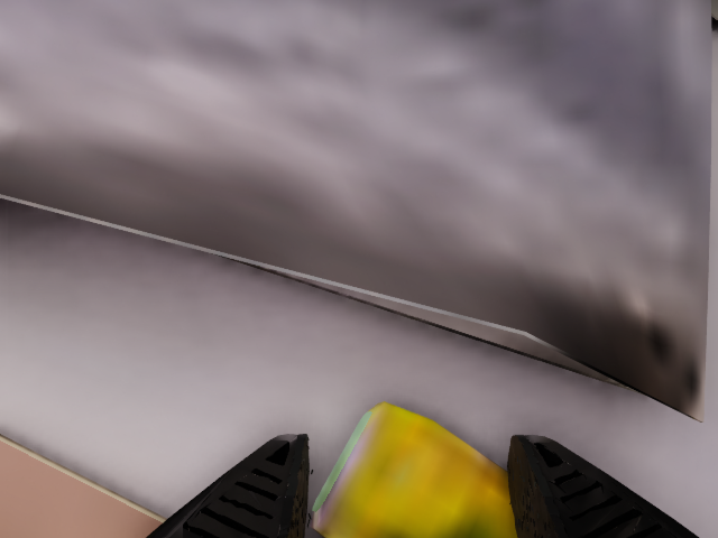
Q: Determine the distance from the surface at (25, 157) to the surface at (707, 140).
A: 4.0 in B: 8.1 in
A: A
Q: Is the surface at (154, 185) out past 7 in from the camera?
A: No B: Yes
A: A
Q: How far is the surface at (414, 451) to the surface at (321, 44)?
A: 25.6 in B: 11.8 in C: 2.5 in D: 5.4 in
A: C
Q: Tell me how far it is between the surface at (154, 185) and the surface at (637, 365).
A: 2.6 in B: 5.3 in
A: A
